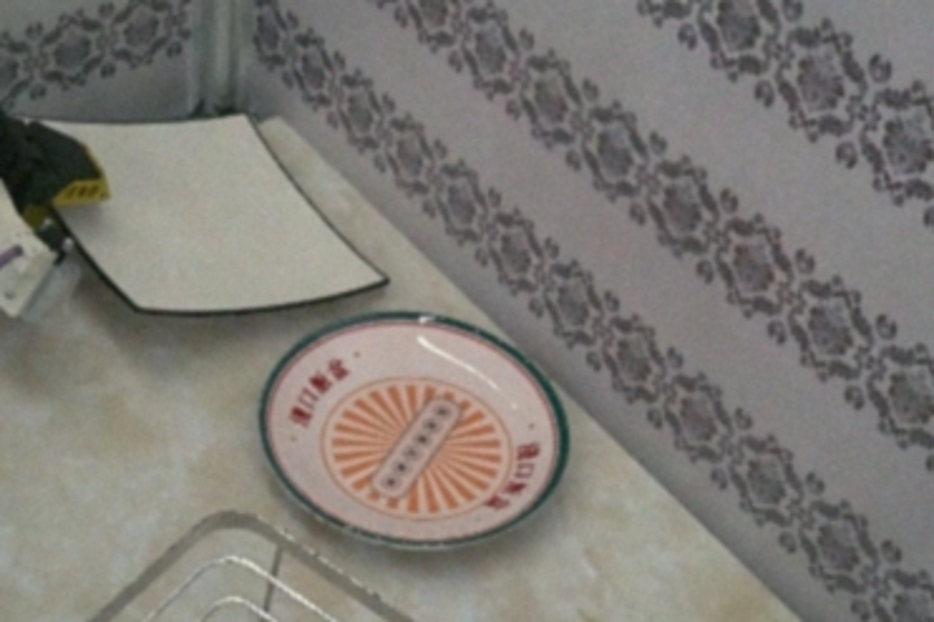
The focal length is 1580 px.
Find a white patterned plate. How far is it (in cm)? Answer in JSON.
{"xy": [441, 477], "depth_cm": 100.8}
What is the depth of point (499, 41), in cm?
102.3
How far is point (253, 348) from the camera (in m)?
1.085
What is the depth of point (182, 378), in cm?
105.5
